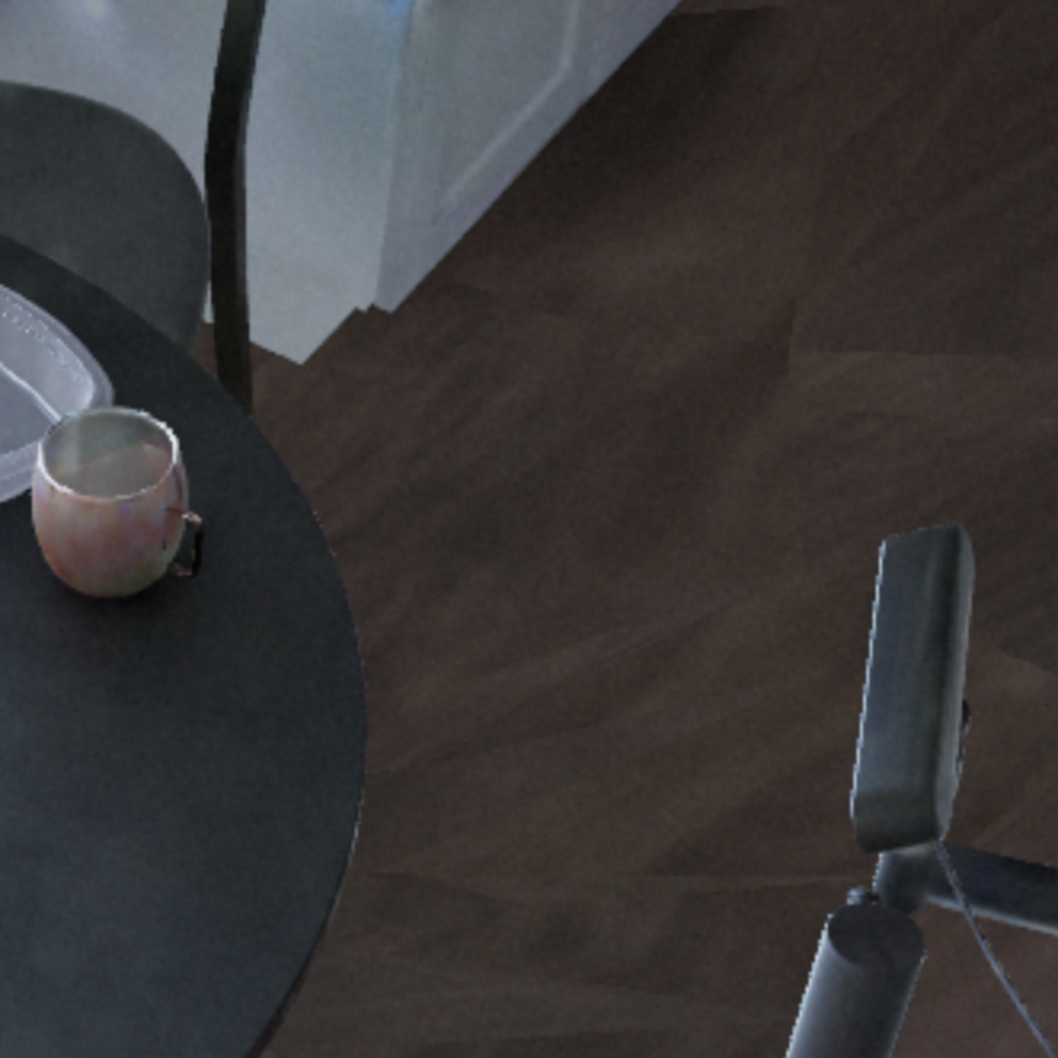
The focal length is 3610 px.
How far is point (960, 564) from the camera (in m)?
1.51
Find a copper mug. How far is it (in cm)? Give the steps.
Pixel: (87, 500)
Edge pixels: (88, 409), (135, 590)
Span in the image = √((135 − 88)² + (590 − 409)²) = 187 px
Physical span ≈ 11.6 cm
Distance = focal length × physical span / span in the image = 3610 × 11.6 / 187 = 223.9 cm
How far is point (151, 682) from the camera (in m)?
2.22
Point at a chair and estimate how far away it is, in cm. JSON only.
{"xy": [161, 257], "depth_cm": 293.6}
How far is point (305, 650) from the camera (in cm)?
224.1
